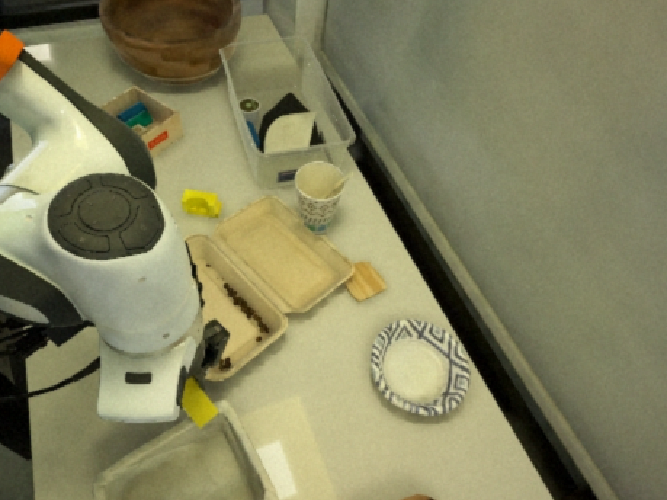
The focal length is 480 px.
Measure how much further back the clear plastic bin at x=285, y=76 is relative to the beige takeout container at x=239, y=250. Approximately 0.263 m.
Distance, the paper cup at x=310, y=189 to the wooden bowl at x=166, y=28? Approximately 0.620 m.
I'd like the distance from the camera to the paper cup at x=310, y=189. Approximately 0.893 m.
If I'm looking through this camera, how far away is the patterned bowl at x=401, y=349? Approximately 0.790 m.
Which one's further back, the wooden bowl at x=166, y=28 or the surface at x=55, y=444? The wooden bowl at x=166, y=28.
